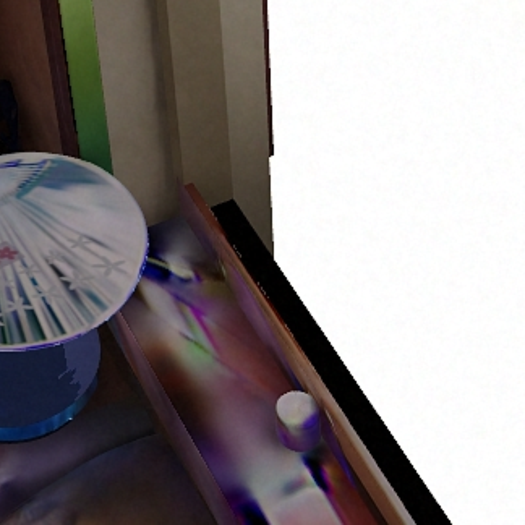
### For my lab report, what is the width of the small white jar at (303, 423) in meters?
0.04 m or so.

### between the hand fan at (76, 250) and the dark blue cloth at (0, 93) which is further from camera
The dark blue cloth sits farther back.

